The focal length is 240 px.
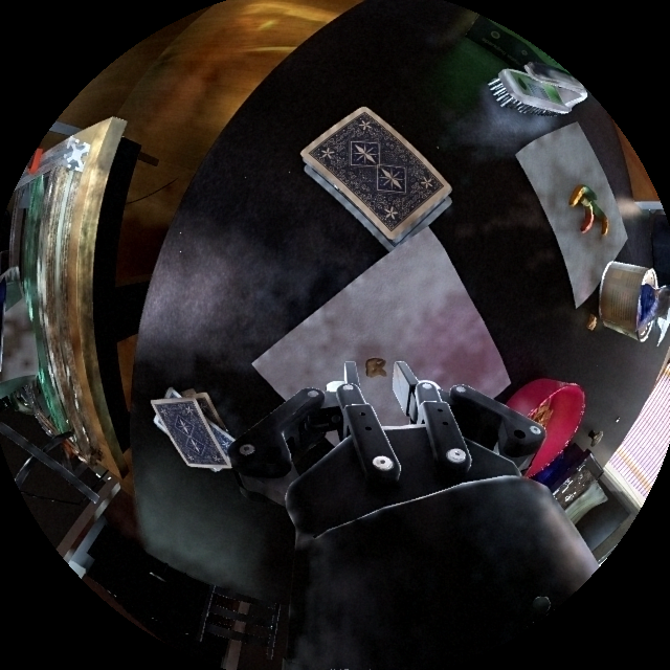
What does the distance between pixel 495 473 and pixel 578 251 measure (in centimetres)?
24.5

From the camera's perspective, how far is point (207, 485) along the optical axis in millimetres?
236

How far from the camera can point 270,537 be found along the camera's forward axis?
0.273m

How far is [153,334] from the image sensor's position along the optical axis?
178mm

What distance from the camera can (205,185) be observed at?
14.2 centimetres

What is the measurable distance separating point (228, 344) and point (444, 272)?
170 millimetres

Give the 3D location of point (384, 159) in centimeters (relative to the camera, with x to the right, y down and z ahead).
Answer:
(3.4, -11.9, 13.2)

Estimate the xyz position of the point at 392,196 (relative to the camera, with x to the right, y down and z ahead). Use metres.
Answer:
(0.038, -0.092, 0.140)

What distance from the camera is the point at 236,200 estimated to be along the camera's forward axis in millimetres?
147

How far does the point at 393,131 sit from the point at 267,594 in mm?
1057

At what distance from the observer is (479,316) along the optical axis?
16.5 centimetres

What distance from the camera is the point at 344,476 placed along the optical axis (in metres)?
0.069

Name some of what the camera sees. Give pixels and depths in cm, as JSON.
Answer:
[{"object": "playing card", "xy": [198, 440], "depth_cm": 19.7}]

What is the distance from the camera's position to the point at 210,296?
6.63 inches

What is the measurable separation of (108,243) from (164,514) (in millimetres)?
467

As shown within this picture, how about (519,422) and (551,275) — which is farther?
(551,275)

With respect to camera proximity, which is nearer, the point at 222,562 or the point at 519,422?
the point at 519,422

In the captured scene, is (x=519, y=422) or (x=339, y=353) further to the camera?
(x=339, y=353)
